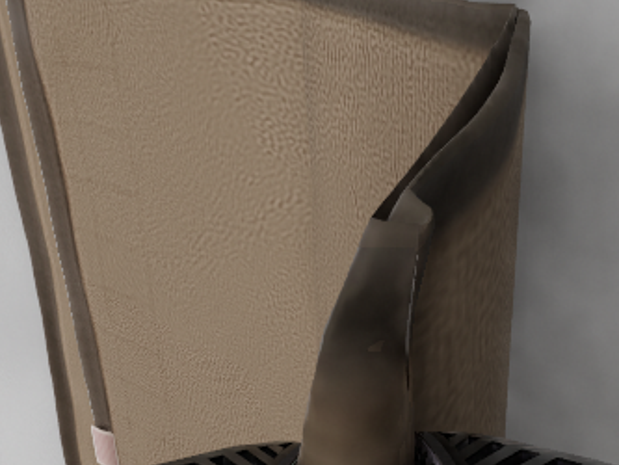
**I'd like to know the distance between the tan cloth located at <300, 218> and the surface at <285, 432>.
A: 61mm
B: 355mm
C: 109mm
D: 197mm**
C

**Which is more close to camera, the tan cloth located at <300, 218> or the surface at <434, 361>?
A: the tan cloth located at <300, 218>
B: the surface at <434, 361>**
B

**Identify whichever of the surface at <508, 123> and the surface at <285, 432> lies farther from the camera.
A: the surface at <508, 123>
B: the surface at <285, 432>**
B

**Tell me how far into the scene the surface at <170, 66> sits, measured from the camera.
A: 292mm
B: 897mm
C: 166mm
D: 512mm**
A

**Camera distance of the surface at <467, 451>?
A: 29mm
B: 64mm**
B

**the camera and the surface at <30, 372> more than 1000mm apart?
A: Yes
B: No**
B

